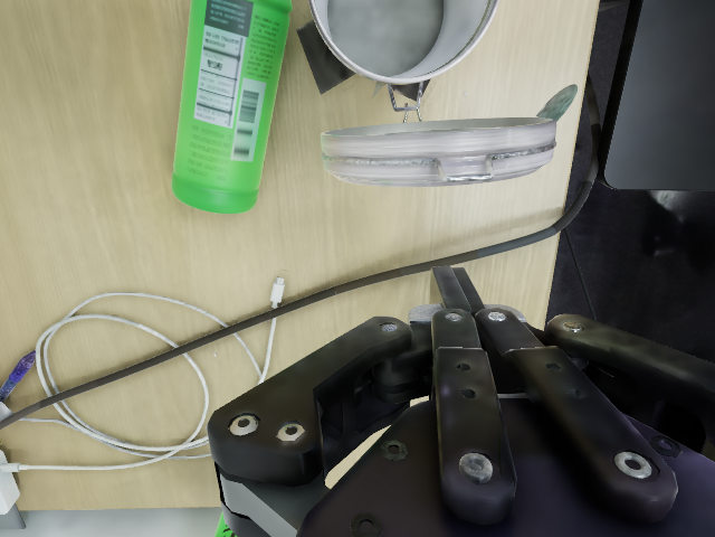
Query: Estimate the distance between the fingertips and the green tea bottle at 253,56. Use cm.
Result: ~22.0 cm
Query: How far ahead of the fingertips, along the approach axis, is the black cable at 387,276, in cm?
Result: ~21.3 cm
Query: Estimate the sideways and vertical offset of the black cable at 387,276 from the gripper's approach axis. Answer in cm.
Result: 1.1 cm to the left; 9.2 cm down
